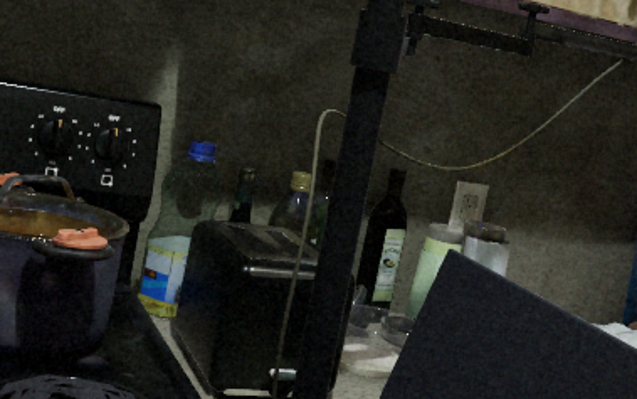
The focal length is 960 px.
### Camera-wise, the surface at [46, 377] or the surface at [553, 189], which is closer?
The surface at [46, 377]

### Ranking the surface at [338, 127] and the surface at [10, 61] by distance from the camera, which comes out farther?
The surface at [338, 127]

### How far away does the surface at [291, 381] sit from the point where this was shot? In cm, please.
Roughly 125 centimeters

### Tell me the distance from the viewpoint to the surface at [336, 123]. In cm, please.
Roughly 165 centimeters

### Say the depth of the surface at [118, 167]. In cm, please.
Roughly 139 centimeters

